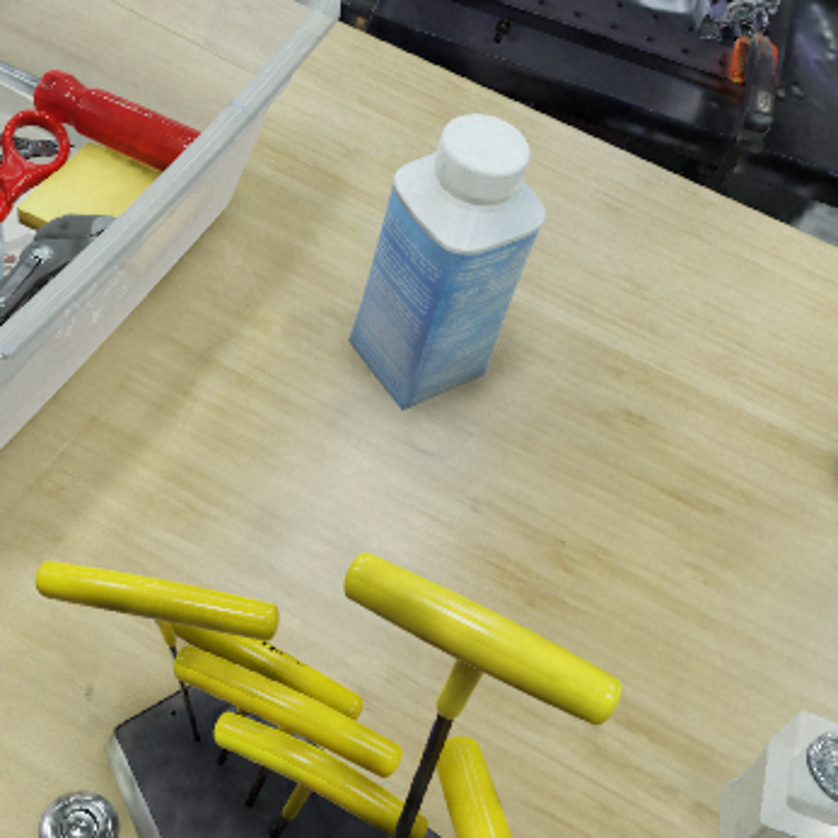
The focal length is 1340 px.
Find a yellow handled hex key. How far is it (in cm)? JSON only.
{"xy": [172, 602], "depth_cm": 41.1}
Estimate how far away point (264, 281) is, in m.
0.711
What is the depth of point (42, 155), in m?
0.733
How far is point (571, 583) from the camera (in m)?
0.625
